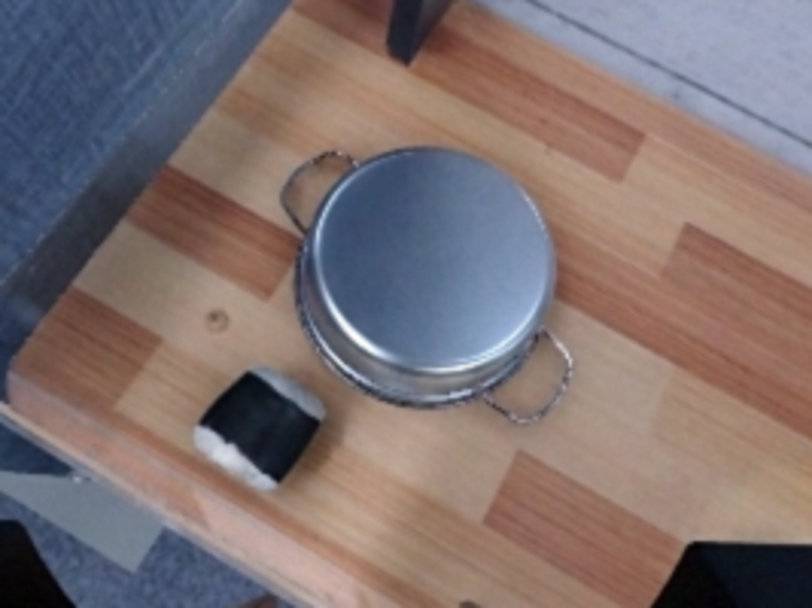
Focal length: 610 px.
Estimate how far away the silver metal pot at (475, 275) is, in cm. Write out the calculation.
True size ≈ 9.4 cm
Edges: (295, 306), (555, 269)
Apparent size = √((555 − 295)² + (306 − 269)²) = 263 px
Depth = focal length × true size ÷ apparent size = 610 × 9.4 ÷ 263 = 21.8 cm
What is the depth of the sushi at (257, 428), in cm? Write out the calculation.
True size ≈ 3.3 cm
Edges: (228, 467), (294, 380)
Apparent size = √((294 − 228)² + (467 − 380)²) = 109 px
Depth = focal length × true size ÷ apparent size = 610 × 3.3 ÷ 109 = 18.5 cm
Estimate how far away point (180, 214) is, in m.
0.238
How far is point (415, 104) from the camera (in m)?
0.259
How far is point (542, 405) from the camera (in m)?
0.228
